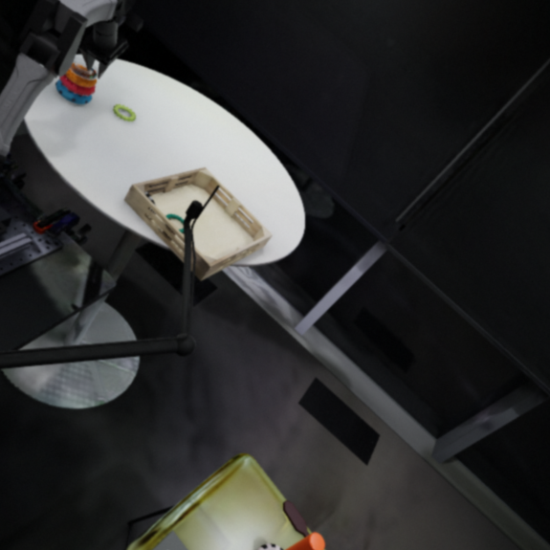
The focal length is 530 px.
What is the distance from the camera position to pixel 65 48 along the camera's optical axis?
3.408 ft

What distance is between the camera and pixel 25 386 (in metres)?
1.961

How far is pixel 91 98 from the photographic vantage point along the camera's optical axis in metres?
1.488

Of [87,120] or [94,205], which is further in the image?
[87,120]

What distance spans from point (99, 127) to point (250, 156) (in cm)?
55.8

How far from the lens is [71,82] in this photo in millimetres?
1420

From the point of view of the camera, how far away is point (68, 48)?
1.039 metres

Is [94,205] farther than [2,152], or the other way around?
[94,205]

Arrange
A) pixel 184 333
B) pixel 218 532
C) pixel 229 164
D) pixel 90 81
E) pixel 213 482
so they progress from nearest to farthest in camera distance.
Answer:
1. pixel 184 333
2. pixel 218 532
3. pixel 213 482
4. pixel 90 81
5. pixel 229 164

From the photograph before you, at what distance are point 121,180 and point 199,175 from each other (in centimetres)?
23.2

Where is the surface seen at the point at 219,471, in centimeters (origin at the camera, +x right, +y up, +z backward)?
(-14.1, -49.7, -133.9)

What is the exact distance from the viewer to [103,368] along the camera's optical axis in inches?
86.58

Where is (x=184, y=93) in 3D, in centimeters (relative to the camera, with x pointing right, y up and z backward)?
(-32.4, 64.7, -188.2)

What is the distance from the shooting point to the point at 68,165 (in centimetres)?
127.2

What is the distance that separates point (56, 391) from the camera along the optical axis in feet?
6.619

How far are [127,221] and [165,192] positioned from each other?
19.2cm

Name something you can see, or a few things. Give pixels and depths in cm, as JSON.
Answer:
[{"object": "dark maroon spatula", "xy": [287, 506], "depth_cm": 134.7}]

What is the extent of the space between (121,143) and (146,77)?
0.465 meters
